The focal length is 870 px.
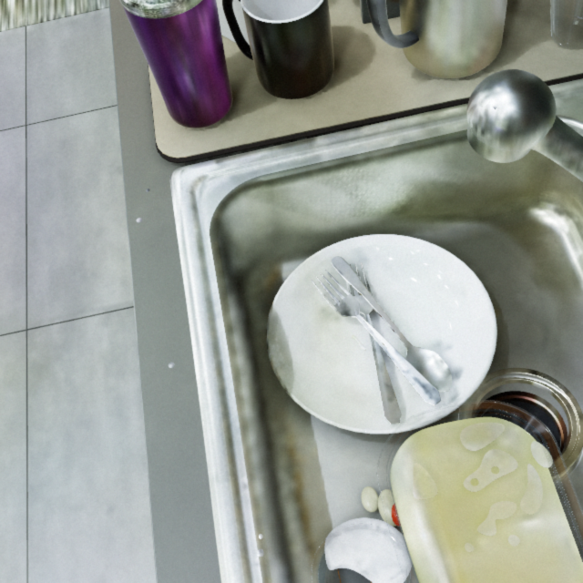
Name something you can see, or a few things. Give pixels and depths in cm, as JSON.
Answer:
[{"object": "utensil", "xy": [390, 411], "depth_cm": 79.1}, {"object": "purple tumbler", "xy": [189, 51], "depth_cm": 77.2}, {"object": "spoon", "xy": [436, 367], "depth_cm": 83.1}, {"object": "fork", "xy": [352, 307], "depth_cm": 85.9}]

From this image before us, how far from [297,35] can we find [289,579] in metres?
0.48

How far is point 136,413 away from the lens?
167.6 cm

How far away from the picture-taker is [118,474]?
1.61m

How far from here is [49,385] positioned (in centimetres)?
173.3

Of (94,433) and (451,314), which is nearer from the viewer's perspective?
(451,314)

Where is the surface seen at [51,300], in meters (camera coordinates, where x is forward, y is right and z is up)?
(1.847, -0.511, -0.018)

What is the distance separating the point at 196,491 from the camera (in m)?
0.67

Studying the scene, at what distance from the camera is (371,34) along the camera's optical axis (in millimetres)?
907

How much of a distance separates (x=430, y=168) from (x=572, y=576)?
1.284 feet

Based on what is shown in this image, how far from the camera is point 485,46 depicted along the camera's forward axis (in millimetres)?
824

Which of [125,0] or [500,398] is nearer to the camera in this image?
[125,0]

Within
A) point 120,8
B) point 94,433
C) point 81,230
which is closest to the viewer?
point 120,8

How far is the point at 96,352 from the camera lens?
69.39 inches

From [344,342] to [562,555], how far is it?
0.939ft

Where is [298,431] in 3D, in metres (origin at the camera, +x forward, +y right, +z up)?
(0.822, 0.006, -0.132)

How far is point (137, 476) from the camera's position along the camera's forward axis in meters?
1.60

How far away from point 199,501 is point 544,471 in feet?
0.95
